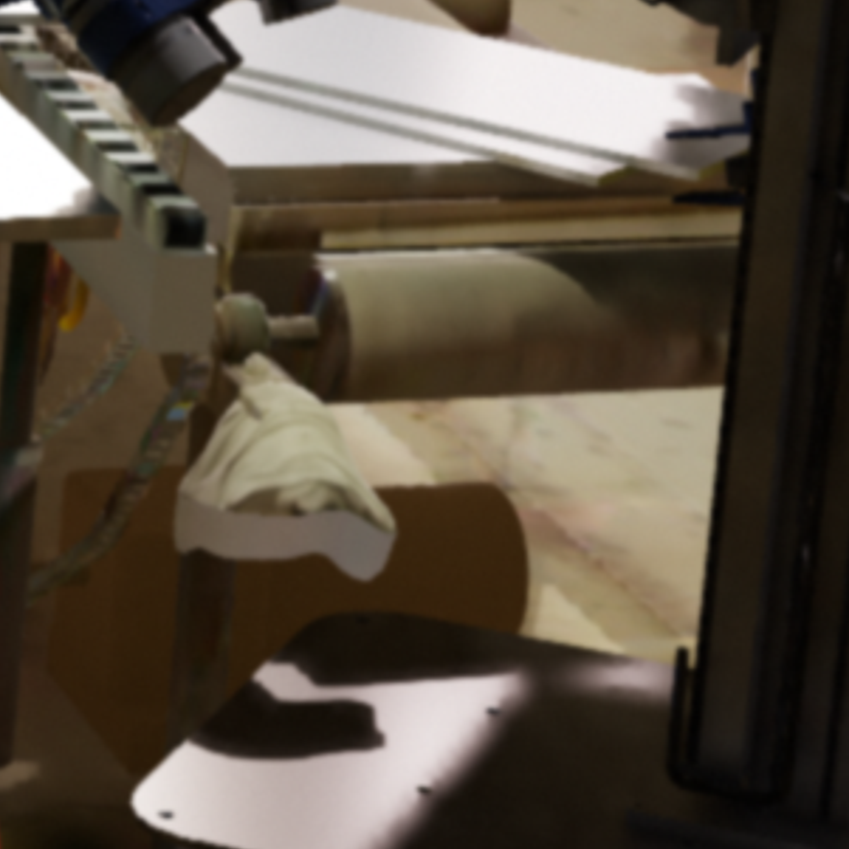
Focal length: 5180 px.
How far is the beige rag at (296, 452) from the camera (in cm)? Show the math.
True size ~ 13.0 cm
Endpoints: (280, 558), (306, 389)
Size in pixels = sqrt((306 - 280)**2 + (558 - 389)**2) = 171 px
Distance from the camera = focal length * true size / size in pixels = 5180 * 13.0 / 171 = 393.8 cm
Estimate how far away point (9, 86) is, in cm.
367.6
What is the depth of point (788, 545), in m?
3.810
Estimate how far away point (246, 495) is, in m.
3.880
